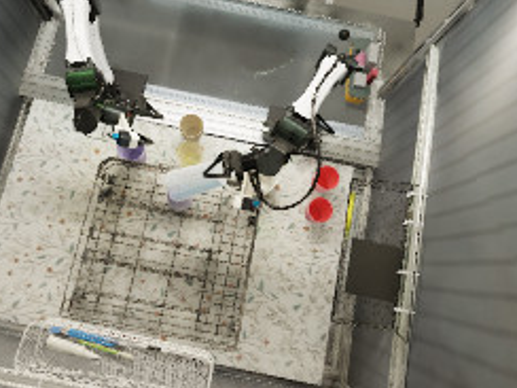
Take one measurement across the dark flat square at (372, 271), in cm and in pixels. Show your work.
True size ≈ 13.7 cm
Endpoints: (368, 296), (378, 243)
Size in the image = √((378 - 368)² + (296 - 243)²) = 54 px
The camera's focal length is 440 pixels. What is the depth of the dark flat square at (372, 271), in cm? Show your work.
Distance = focal length × true size / size in the image = 440 × 13.7 / 54 = 111.6 cm
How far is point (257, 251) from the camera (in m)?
1.403
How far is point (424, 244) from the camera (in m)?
1.039
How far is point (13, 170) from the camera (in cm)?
140.7
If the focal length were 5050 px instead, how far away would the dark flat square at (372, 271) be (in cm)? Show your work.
Distance = focal length × true size / size in the image = 5050 × 13.7 / 54 = 1281.2 cm
